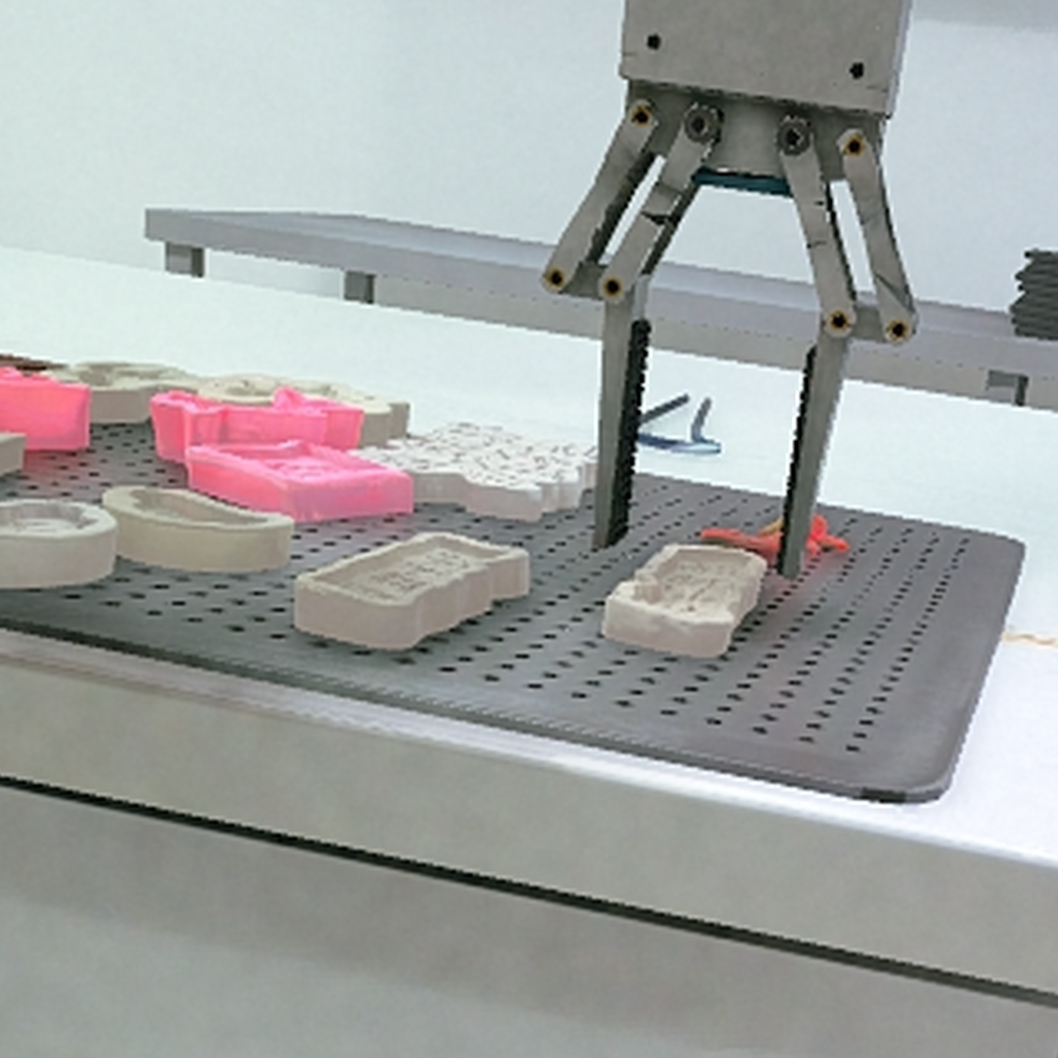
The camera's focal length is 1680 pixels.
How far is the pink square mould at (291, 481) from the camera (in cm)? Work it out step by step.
Actual size: about 8.5 cm
Edge pixels: (188, 481), (412, 481)
Size in pixels = 412 - 188 = 224 px
Distance from the camera = focal length * actual size / size in pixels = 1680 * 8.5 / 224 = 63.8 cm
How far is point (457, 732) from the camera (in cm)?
43.3
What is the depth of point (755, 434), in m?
1.02
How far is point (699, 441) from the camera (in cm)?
93.4
